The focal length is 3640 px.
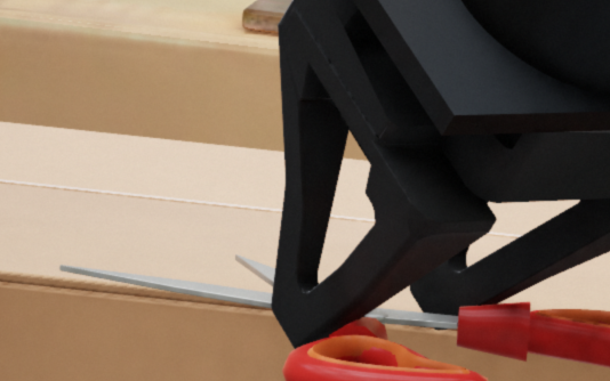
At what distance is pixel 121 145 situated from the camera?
1.157 meters

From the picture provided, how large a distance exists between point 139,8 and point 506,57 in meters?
0.674

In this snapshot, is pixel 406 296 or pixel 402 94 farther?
pixel 406 296

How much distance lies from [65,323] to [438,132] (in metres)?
0.200

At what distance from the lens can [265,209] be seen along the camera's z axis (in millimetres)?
1065

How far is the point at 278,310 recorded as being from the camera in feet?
2.720

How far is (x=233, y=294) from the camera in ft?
2.799

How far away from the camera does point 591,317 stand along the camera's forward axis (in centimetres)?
84.4

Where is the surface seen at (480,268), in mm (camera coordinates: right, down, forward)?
(40, 18, 840)

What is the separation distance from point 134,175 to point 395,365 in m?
0.337

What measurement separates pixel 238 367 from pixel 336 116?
0.155 meters

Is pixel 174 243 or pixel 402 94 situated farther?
pixel 174 243

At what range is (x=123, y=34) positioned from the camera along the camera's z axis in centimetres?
137.4

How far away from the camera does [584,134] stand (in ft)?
2.518

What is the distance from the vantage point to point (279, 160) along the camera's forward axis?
1.158 metres

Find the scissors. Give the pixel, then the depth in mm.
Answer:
(578, 335), 827 mm

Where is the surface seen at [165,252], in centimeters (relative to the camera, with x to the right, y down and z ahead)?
(-3.8, 1.7, 98.7)

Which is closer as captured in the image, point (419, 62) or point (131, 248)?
point (419, 62)
